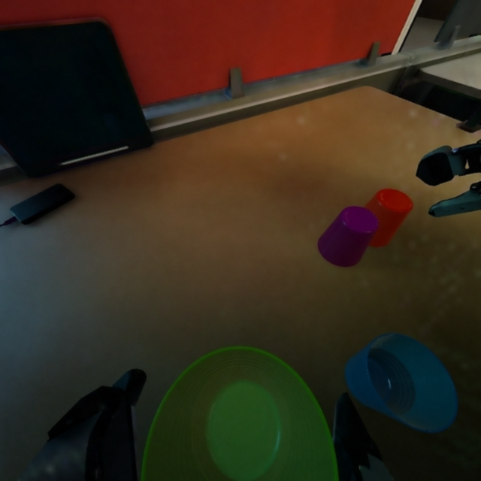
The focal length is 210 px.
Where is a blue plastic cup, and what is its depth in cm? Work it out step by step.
Position in the image: (429, 388)
Edge pixels: (388, 416), (423, 344)
Apparent span = sqrt((423 - 388)^2 + (416 - 344)^2) = 80 px
Actual span ≈ 7.9 cm
Depth = focal length * actual span / apparent span = 210 * 7.9 / 80 = 20.7 cm
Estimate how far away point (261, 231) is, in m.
0.40
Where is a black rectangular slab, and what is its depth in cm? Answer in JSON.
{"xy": [31, 213], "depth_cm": 41.8}
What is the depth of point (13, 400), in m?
0.25
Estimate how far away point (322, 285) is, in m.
0.34
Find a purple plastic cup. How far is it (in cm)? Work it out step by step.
Position in the image: (337, 246)
Edge pixels: (329, 261), (371, 211)
Apparent span = sqrt((371 - 329)^2 + (261 - 211)^2) = 65 px
Actual span ≈ 10.3 cm
Depth = focal length * actual span / apparent span = 210 * 10.3 / 65 = 33.3 cm
